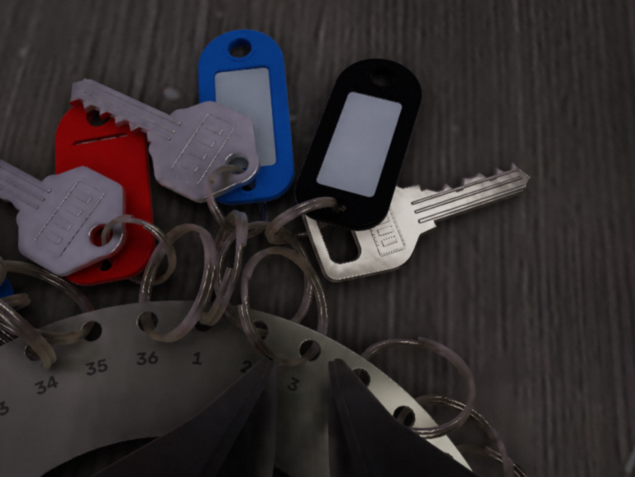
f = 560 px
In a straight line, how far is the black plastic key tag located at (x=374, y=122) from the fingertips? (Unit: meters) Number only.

0.063

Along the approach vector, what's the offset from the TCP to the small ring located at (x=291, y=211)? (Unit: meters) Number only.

0.026

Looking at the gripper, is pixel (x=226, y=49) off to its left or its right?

left

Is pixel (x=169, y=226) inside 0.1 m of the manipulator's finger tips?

Yes.

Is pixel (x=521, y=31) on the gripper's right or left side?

right

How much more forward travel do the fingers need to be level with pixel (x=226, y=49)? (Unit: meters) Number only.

0.076

